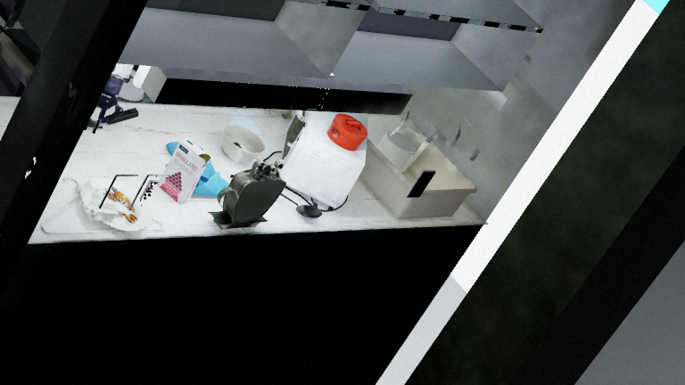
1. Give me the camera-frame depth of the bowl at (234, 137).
4.56 m
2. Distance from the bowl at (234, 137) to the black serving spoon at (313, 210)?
0.37 m
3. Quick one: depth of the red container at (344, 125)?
4.47 m
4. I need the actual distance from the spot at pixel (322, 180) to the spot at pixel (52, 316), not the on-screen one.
1.01 m
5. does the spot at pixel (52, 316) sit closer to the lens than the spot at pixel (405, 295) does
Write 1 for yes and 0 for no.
1
